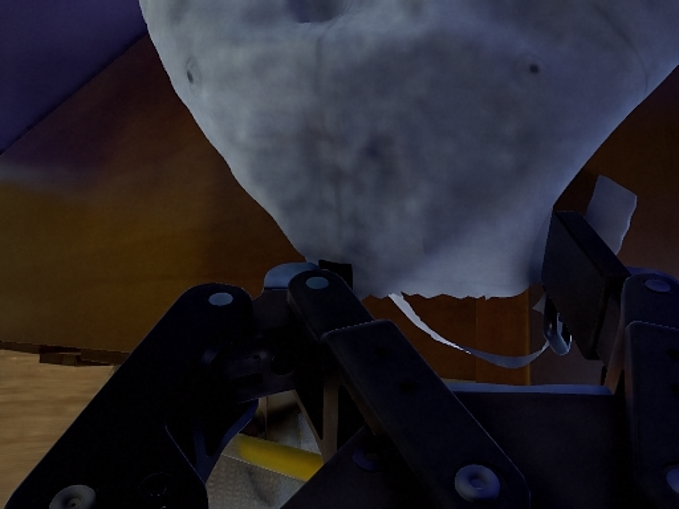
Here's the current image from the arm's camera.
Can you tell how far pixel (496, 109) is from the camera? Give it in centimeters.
12.1 centimeters.
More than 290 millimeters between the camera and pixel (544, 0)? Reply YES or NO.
NO.
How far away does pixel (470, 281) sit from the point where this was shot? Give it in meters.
0.141 meters.
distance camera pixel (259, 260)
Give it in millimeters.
513 millimeters.
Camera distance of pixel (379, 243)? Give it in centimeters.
13.1 centimeters.
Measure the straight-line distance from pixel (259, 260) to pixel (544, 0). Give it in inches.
15.8 inches.
